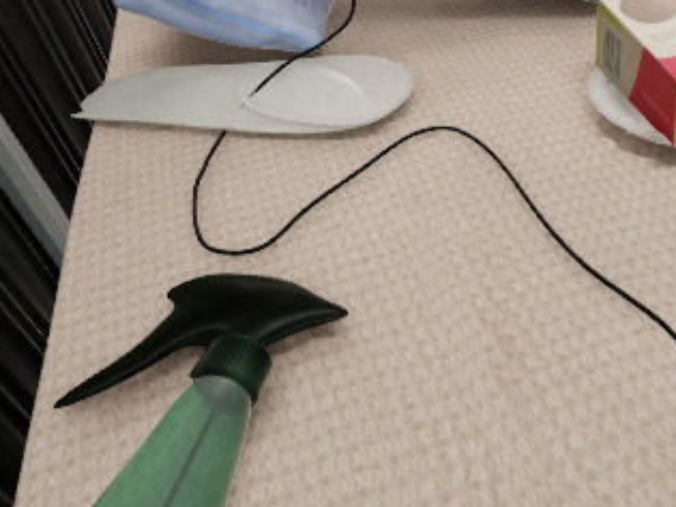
Where along the depth axis is the point at (260, 288), counting from the camera?

39.3 centimeters

Check whether the point at (582, 454) lies at a greater depth than the point at (155, 297). (yes/no)

no

how far is it the point at (112, 228) to the point at (567, 11)

39.4 centimeters

Which is closest to the camera between the point at (136, 80) and the point at (112, 228)?

the point at (112, 228)

Say the depth of the point at (621, 22).

42.2 centimeters

Estimate the true distance between the point at (582, 454) and the point at (136, 80).

47.4 centimeters

Say the depth of the point at (567, 11).

57.8 centimeters

